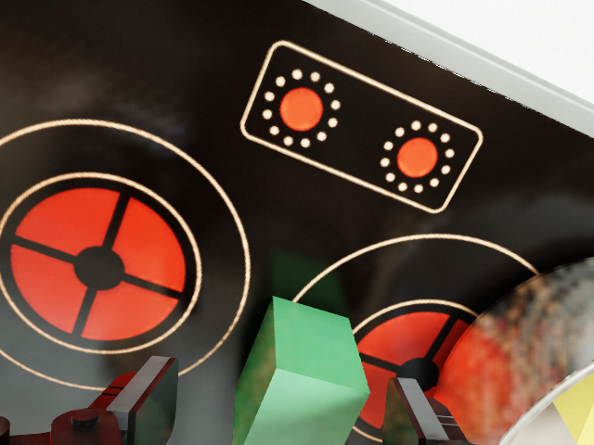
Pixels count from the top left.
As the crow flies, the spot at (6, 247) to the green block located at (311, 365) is 0.10 m.
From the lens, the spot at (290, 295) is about 0.17 m away.
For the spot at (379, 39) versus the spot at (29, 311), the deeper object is the spot at (29, 311).
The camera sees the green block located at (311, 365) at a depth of 0.14 m.
